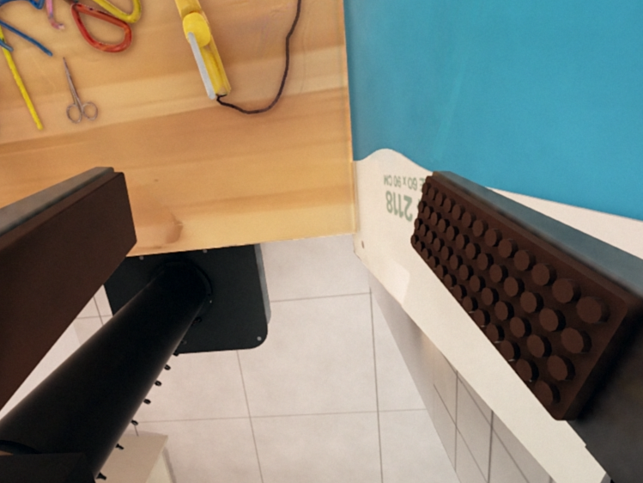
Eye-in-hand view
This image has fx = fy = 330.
Find the distance between point column 177, row 322 and the camera. In centimeters, please.

72.2

i need the depth for the yellow hot glue gun near column 190, row 14
In centimeters, please.

35.4

Give the range difference of point column 237, row 284 relative to point column 138, row 369. In centimeters, please.

39.4

distance camera point column 251, row 329
In centimeters, please.

99.0

Now determine: point column 504, row 380 or point column 12, row 302, which is farther from the camera?

point column 504, row 380

